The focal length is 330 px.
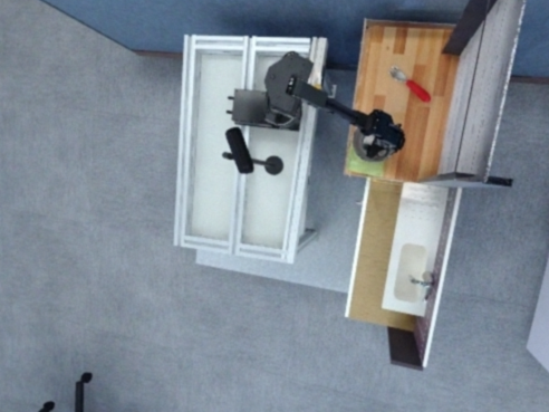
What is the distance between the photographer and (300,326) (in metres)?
1.614

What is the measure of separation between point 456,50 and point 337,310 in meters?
1.160

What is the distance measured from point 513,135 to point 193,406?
6.733 feet

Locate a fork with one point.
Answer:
(398, 76)

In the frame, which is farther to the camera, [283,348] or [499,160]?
[283,348]

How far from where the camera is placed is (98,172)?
74.54 inches

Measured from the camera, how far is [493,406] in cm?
137.3

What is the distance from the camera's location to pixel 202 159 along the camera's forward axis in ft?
3.738

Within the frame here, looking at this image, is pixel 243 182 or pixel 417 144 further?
pixel 243 182

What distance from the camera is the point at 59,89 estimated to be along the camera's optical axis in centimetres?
192.9

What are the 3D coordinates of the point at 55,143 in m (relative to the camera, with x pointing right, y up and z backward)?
(-1.186, 0.332, -1.961)

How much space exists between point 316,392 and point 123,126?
1675 mm

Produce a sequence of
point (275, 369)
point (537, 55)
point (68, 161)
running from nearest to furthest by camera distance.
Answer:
point (537, 55), point (275, 369), point (68, 161)

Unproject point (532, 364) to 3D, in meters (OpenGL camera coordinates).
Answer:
(1.119, -0.687, -1.320)

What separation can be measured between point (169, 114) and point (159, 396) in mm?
1536

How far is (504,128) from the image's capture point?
1.316 metres

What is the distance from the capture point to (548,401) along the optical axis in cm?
130.8

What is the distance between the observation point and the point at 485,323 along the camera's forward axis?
1.368 m
